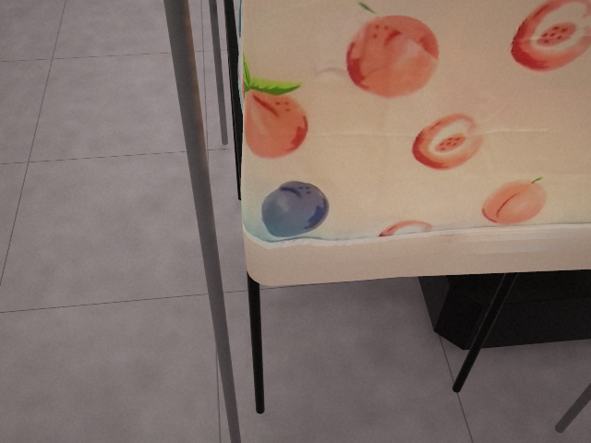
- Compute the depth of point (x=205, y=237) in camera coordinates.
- about 2.6 ft
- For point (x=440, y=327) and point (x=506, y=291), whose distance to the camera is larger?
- point (x=440, y=327)
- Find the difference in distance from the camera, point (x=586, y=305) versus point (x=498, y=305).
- about 0.8 ft
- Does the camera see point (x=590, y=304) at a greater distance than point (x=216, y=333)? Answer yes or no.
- yes
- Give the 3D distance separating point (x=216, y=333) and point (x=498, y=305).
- about 2.0 ft
